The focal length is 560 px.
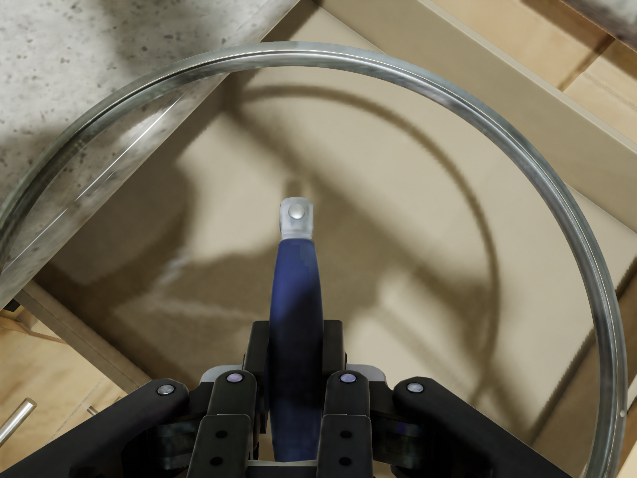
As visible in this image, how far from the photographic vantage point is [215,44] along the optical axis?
0.348 m

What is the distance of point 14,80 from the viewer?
0.330m

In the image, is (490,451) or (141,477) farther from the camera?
(141,477)

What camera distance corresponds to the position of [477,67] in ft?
1.475

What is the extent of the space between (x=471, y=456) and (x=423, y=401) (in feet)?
0.063

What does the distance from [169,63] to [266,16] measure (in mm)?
72

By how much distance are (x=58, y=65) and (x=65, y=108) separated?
0.096ft

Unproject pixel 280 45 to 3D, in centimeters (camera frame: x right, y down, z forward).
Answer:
(-1.9, -9.8, 28.4)

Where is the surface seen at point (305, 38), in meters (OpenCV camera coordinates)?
(-0.012, -0.182, 0.509)

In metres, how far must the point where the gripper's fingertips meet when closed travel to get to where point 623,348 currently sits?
0.163

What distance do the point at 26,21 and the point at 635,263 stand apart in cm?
49.4

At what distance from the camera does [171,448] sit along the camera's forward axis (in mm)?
150

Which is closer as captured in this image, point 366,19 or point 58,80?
point 58,80

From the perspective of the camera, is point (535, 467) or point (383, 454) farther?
point (383, 454)

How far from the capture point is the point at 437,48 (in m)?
0.462

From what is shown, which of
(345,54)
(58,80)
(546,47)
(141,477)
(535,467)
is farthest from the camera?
(546,47)

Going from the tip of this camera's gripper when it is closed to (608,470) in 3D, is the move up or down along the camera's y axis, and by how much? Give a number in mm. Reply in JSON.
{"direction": "down", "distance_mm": 65}

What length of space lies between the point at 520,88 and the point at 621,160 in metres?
0.094

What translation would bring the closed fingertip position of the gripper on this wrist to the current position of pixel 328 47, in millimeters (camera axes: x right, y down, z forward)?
(12, -136, 81)

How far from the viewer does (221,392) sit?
0.150 meters

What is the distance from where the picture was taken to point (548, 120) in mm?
445

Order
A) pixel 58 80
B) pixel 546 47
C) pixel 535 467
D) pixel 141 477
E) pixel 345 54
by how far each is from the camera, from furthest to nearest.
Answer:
pixel 546 47 > pixel 58 80 > pixel 345 54 > pixel 141 477 > pixel 535 467

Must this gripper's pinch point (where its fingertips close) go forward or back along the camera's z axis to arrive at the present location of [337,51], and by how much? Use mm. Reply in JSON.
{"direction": "forward", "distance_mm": 80}

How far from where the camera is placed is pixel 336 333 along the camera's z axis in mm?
188

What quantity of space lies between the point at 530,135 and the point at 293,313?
14.22 inches

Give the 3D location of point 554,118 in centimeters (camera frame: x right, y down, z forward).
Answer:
(18.5, -9.4, 44.0)

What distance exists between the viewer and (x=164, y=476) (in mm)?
152
